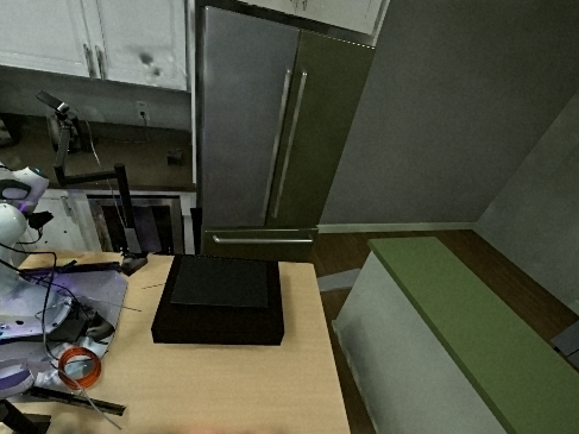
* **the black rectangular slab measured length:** 340 millimeters
